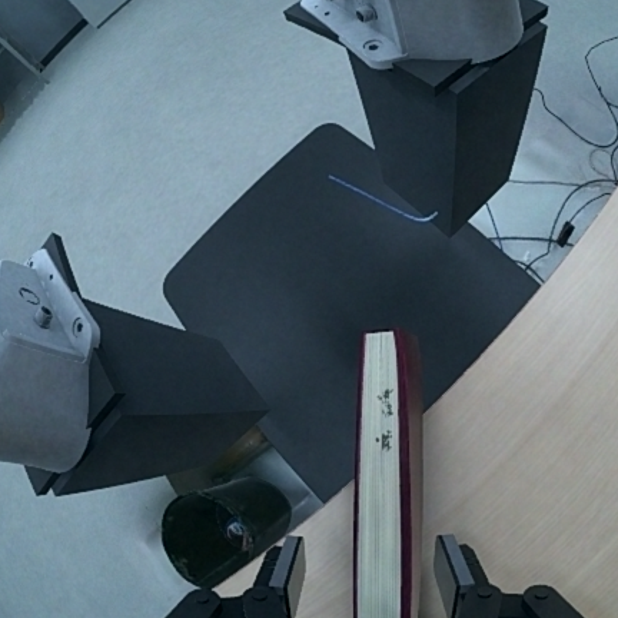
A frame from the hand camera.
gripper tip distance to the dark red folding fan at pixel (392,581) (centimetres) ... 5.5
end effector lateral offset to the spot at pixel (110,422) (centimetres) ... left 20.3
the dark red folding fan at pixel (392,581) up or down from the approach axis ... down
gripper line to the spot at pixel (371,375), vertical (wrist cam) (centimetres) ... up 7.1
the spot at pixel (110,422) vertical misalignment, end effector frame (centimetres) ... up 1.1
